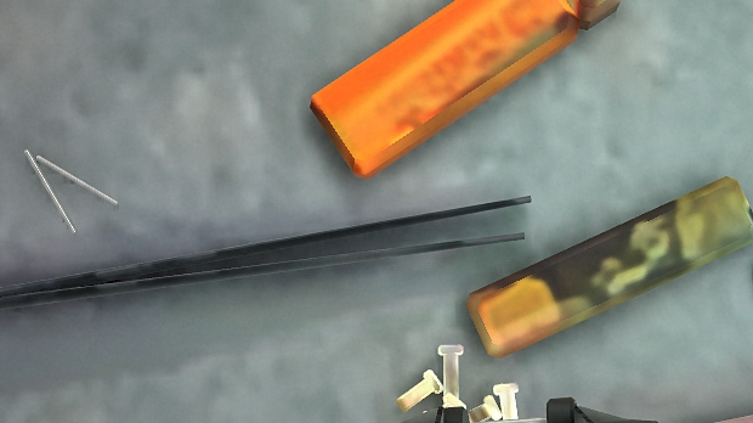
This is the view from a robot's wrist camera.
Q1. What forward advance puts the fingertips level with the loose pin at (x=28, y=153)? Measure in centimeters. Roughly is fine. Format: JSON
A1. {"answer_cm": 5}

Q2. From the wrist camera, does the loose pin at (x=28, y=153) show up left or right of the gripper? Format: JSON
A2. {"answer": "left"}

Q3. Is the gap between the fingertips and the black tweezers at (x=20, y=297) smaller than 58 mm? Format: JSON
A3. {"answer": false}

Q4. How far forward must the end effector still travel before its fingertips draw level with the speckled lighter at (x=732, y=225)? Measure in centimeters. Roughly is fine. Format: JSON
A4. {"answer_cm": 4}

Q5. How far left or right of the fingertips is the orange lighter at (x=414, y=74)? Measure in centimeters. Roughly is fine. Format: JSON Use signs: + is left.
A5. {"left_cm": 2}

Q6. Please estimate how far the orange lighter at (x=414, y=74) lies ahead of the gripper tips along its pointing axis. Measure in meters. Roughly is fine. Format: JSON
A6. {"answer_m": 0.05}

